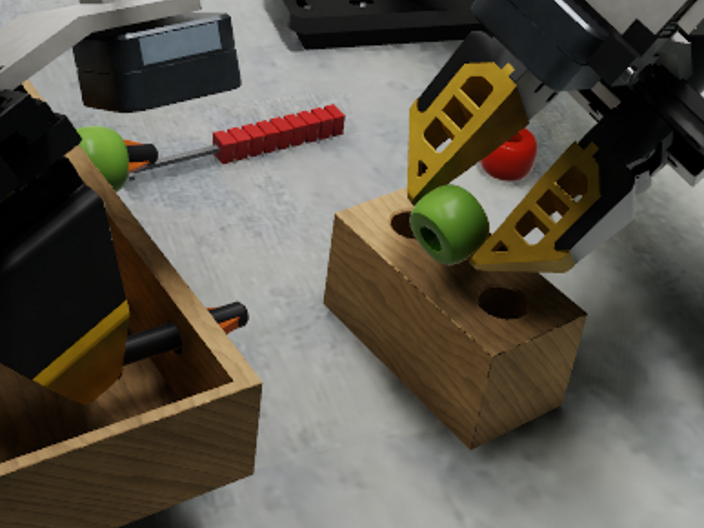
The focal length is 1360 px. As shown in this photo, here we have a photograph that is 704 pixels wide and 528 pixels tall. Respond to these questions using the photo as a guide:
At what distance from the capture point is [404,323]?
1.793 feet

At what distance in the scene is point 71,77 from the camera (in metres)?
0.71

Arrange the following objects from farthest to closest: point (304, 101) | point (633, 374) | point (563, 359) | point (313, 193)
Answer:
point (304, 101) → point (313, 193) → point (633, 374) → point (563, 359)

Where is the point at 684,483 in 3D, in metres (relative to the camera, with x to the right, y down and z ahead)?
(0.130, 0.085, 0.537)

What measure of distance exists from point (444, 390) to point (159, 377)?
123mm

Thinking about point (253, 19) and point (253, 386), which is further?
point (253, 19)

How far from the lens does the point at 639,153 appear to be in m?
0.47

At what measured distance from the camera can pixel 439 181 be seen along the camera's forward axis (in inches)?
20.53

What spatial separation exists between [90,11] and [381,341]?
0.22 meters

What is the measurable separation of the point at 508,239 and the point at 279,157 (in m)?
0.21

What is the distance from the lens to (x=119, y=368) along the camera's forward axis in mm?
426

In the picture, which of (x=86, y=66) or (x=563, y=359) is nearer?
(x=86, y=66)

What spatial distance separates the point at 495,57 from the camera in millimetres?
494

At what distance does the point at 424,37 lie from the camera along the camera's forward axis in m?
0.78

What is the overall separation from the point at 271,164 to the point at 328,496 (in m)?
0.21

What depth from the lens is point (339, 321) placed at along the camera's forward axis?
58.8 centimetres

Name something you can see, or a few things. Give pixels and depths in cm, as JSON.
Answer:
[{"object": "pin", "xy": [144, 348], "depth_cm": 44.2}, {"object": "green bead", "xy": [453, 208], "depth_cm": 50.3}, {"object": "hook", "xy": [226, 142], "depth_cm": 66.1}]

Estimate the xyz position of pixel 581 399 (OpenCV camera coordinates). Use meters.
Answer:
(0.095, 0.056, 0.567)
